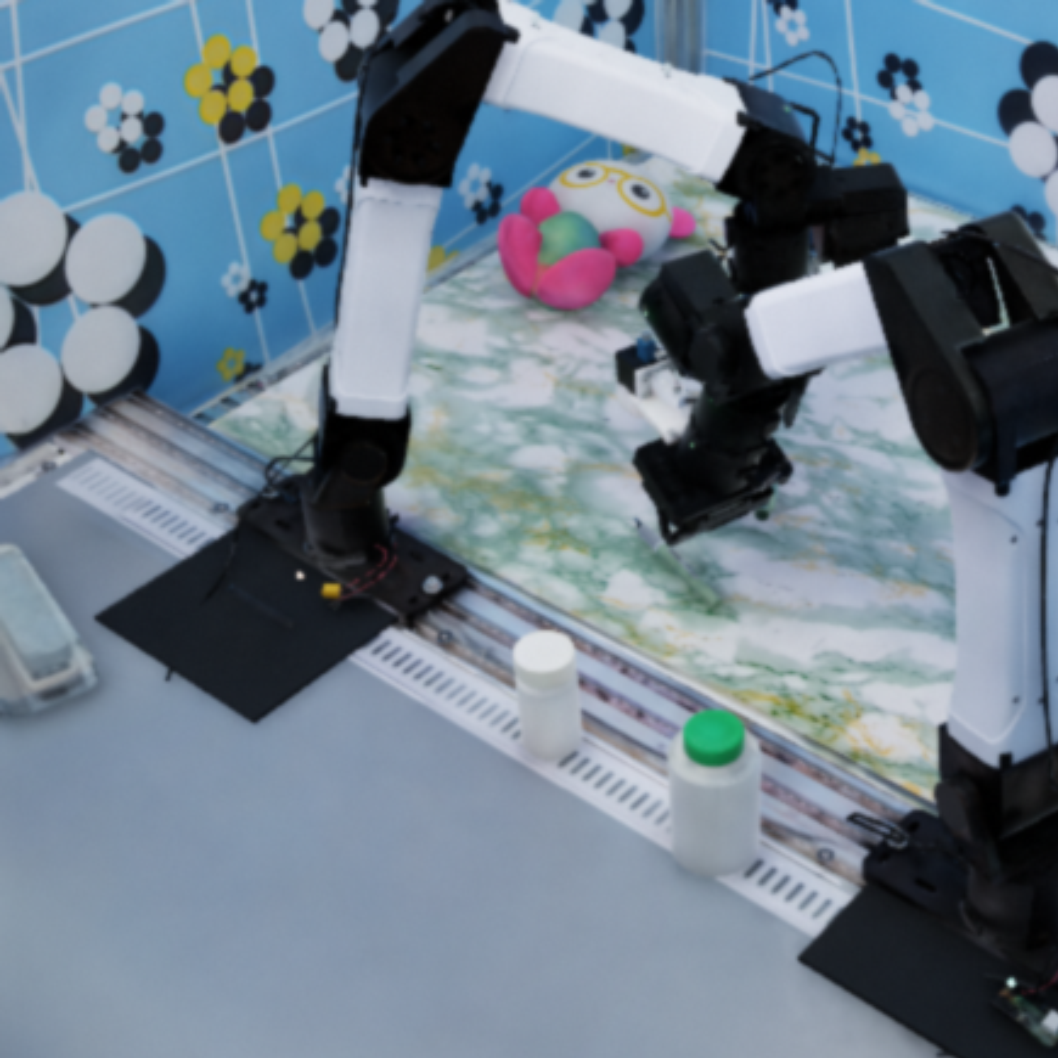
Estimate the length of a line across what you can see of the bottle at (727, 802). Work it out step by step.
Actual size ≈ 5.9 cm
Endpoints: (669, 804), (761, 801)
Size in the image = sqrt((761 - 669)^2 + (804 - 801)^2) = 92 px
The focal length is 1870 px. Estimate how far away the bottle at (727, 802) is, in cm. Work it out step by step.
Distance from the camera = focal length * actual size / size in the image = 1870 * 5.9 / 92 = 119.9 cm
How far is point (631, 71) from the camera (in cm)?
125.1
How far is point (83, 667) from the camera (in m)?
1.35
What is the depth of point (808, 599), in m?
1.45
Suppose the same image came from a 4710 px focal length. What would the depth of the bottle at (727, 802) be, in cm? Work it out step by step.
Distance from the camera = focal length * actual size / size in the image = 4710 * 5.9 / 92 = 302.1 cm
